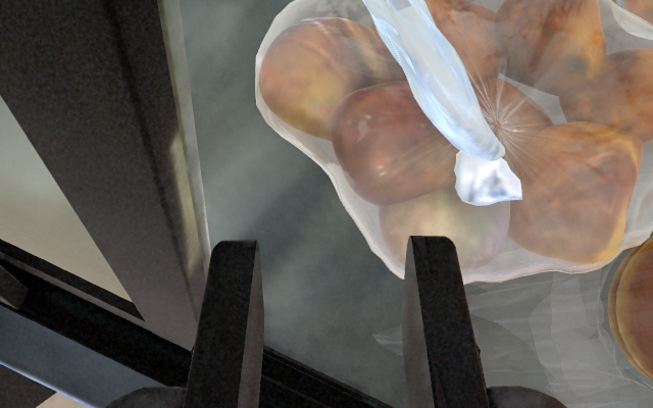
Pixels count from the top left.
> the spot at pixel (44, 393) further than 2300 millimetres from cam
no
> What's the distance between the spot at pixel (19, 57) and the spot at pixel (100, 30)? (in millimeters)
~28 millimetres
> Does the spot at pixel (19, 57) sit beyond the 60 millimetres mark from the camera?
yes
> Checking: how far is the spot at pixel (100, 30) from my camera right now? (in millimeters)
About 94 millimetres from the camera.
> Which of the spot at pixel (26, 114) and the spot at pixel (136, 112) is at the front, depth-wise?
Going with the spot at pixel (136, 112).
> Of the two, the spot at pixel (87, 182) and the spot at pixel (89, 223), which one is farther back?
My answer is the spot at pixel (89, 223).
